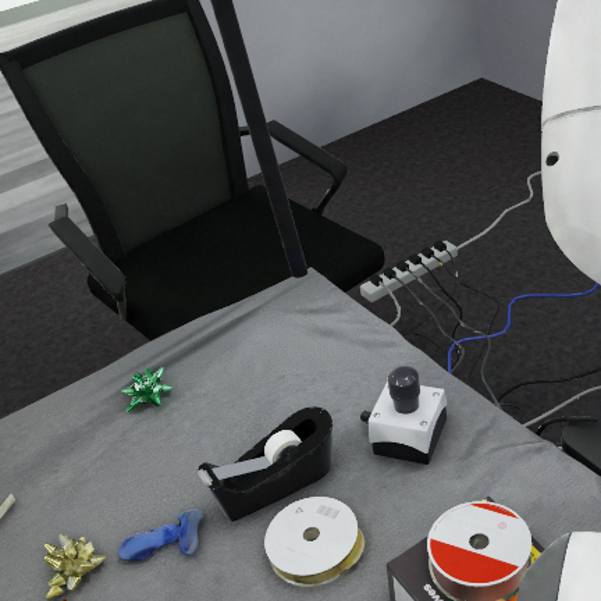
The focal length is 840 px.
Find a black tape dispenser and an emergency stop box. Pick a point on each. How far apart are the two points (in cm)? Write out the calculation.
Black tape dispenser: pixel (269, 482), depth ≈ 92.7 cm
Emergency stop box: pixel (401, 434), depth ≈ 95.8 cm
Offset across the image ≈ 15.4 cm
Depth offset = 95.8 - 92.7 = 3.1 cm
Distance = √(offset across the image² + depth offset²) = √(15.4² + 3.1²) = 15.7 cm
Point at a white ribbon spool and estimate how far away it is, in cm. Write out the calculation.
Position in the image: (305, 519)
Edge pixels: (270, 561), (357, 521)
Apparent size = √((357 - 270)² + (561 - 521)²) = 96 px
True size ≈ 9.9 cm
Depth = focal length × true size / apparent size = 840 × 9.9 / 96 = 86.6 cm
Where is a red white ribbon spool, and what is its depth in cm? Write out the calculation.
Position in the image: (489, 568)
Edge pixels: (428, 550), (530, 550)
Apparent size = 530 - 428 = 102 px
True size ≈ 9.4 cm
Depth = focal length × true size / apparent size = 840 × 9.4 / 102 = 77.4 cm
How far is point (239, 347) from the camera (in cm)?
118.0
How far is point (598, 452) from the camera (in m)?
0.97
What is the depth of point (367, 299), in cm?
241.2
